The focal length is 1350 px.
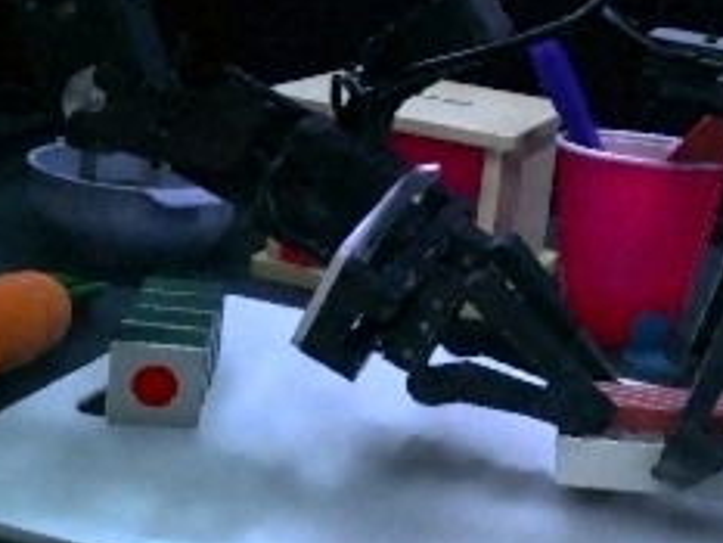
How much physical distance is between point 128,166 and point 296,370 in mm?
274

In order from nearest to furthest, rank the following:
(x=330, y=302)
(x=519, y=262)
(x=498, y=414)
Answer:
(x=330, y=302)
(x=519, y=262)
(x=498, y=414)

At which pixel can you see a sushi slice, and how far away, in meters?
(166, 386), 0.561 meters

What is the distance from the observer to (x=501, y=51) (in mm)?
430

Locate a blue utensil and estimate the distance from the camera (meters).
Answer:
(572, 103), 0.725 meters

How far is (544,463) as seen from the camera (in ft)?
1.860

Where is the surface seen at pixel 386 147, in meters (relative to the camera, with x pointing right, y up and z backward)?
(0.010, 0.048, -0.529)

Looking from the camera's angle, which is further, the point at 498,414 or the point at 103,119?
the point at 498,414

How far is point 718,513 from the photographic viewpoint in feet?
1.758

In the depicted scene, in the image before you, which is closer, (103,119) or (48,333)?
(103,119)

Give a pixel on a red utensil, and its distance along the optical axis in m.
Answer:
[705, 138], 0.666 m

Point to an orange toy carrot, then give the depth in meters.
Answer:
(57, 299), 0.634 meters

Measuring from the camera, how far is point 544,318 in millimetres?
543

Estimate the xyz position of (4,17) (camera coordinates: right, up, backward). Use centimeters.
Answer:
(-29.5, 21.2, -116.5)

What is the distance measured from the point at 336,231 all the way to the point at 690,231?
26.0 centimetres

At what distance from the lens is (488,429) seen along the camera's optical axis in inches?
23.49

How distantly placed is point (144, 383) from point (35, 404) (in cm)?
5.1

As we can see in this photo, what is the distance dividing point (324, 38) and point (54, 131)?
0.219 m

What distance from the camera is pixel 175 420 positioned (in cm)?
56.6

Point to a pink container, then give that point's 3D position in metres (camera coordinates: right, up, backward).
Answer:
(622,231), at (0.136, 0.021, -0.697)

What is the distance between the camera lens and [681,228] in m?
0.701

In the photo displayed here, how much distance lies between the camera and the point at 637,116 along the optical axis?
0.981m
